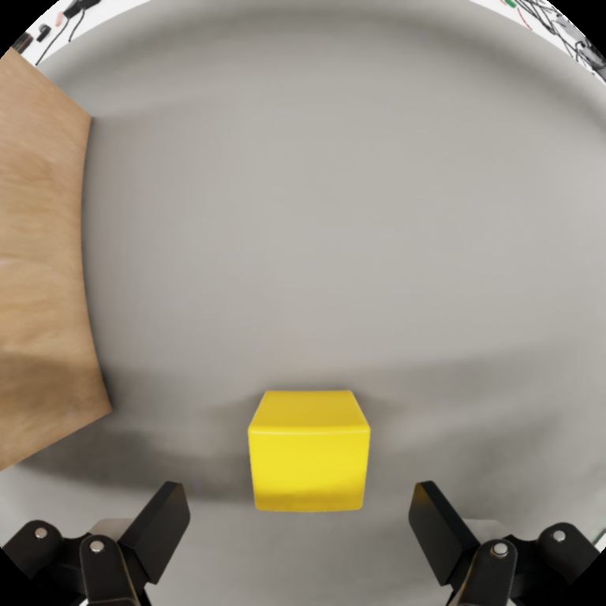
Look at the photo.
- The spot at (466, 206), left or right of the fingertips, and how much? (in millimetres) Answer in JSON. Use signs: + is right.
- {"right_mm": 111}
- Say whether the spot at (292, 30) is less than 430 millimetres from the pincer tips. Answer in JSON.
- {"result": true}
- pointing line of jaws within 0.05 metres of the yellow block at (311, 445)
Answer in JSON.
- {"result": true}
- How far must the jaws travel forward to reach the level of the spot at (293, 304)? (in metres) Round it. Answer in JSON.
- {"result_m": 0.06}
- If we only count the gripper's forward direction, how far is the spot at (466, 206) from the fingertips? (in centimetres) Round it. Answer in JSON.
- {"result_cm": 6}
